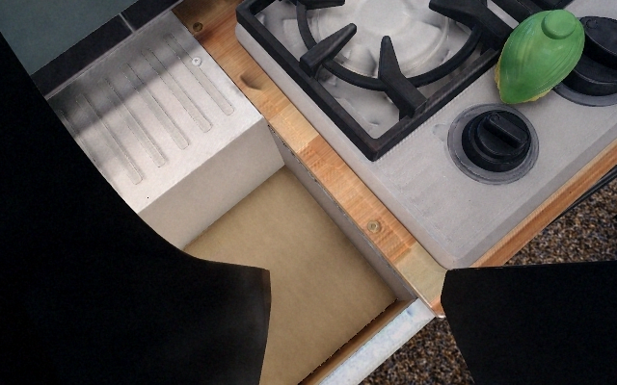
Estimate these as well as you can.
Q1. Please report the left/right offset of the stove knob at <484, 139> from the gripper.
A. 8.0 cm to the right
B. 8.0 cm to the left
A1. A. 8.0 cm to the right

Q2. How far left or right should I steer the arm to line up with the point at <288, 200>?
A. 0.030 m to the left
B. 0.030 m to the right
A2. A. 0.030 m to the left

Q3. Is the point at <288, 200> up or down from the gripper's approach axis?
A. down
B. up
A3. A. down

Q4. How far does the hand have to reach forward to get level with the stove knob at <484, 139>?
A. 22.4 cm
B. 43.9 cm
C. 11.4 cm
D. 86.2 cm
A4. C. 11.4 cm

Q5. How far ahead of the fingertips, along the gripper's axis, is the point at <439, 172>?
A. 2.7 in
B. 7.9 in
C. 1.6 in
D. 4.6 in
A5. D. 4.6 in

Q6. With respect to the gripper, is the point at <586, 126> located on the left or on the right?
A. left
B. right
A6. B. right

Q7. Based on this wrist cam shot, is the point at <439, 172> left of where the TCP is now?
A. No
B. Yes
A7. A. No

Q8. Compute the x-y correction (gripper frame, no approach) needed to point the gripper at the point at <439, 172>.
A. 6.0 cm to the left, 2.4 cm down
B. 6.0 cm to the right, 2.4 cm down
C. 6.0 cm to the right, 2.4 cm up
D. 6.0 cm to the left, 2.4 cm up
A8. B. 6.0 cm to the right, 2.4 cm down

